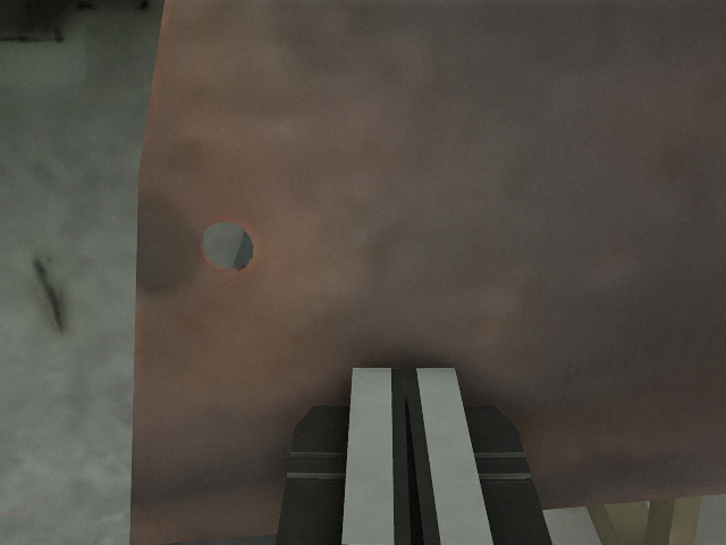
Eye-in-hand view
What depth does the camera see the point at [166, 416] at? Around 12 cm
Compute the norm of the vector from the point at [692, 300] to the point at [83, 256]. Around 97 cm
What's the range from the camera to the point at [614, 499]? Around 12 cm
Not the pixel distance, the real one: how far is the point at [614, 499] from the point at [558, 469]? Around 1 cm
